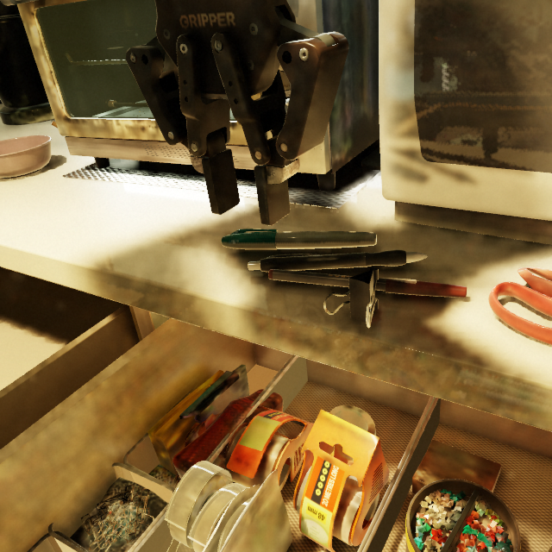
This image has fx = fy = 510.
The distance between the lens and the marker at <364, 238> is 0.424 m.
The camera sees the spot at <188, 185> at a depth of 0.640 m.
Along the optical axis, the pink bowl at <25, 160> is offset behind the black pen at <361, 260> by 0.345 m.
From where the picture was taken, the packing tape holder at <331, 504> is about 0.385 m away.
